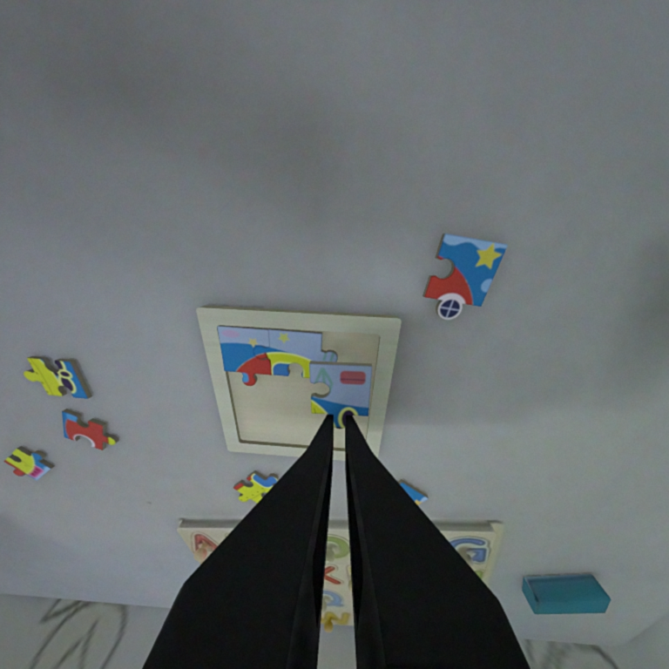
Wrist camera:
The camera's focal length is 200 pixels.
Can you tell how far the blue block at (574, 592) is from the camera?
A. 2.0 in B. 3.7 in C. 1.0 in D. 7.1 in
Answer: D
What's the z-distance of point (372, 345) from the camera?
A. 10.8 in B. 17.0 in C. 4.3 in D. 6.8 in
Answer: C
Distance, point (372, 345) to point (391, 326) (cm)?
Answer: 1.5 cm
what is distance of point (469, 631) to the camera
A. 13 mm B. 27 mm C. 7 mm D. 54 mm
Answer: B
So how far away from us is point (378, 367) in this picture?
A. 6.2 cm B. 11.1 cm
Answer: B
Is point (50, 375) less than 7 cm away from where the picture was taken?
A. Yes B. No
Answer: B
